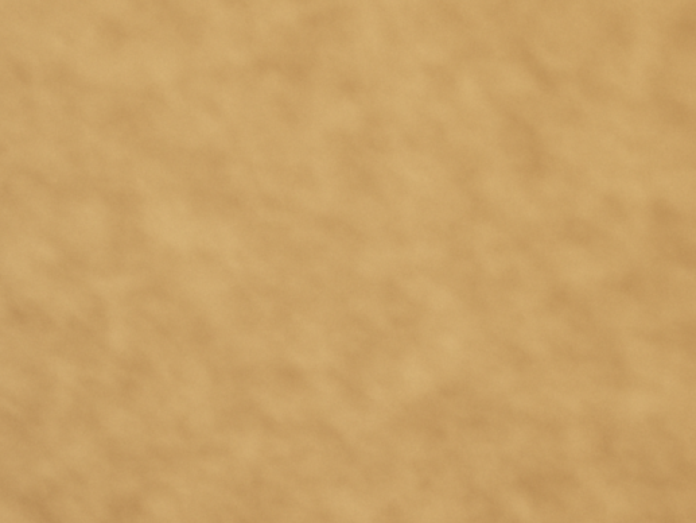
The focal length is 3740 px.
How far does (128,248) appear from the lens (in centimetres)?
40.8

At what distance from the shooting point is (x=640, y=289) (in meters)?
0.38

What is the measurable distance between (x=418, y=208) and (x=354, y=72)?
17 millimetres

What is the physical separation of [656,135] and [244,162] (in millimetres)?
48

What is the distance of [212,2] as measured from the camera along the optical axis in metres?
0.38

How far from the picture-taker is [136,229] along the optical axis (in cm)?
40.6

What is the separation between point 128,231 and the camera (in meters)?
0.41

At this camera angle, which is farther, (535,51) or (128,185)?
(128,185)

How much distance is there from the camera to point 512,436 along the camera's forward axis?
1.316 feet

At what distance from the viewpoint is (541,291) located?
1.270 feet

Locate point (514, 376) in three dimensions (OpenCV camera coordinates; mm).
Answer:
(18, 12, 396)

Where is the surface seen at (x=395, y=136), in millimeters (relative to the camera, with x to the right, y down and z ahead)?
(5, -13, 383)

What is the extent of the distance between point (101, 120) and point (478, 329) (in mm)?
46

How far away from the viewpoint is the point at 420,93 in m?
0.38

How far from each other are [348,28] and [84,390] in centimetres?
6.8

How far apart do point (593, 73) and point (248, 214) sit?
0.157ft

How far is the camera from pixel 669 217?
374mm

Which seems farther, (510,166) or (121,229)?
(121,229)

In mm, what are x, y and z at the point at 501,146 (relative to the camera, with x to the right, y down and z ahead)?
(15, -12, 378)
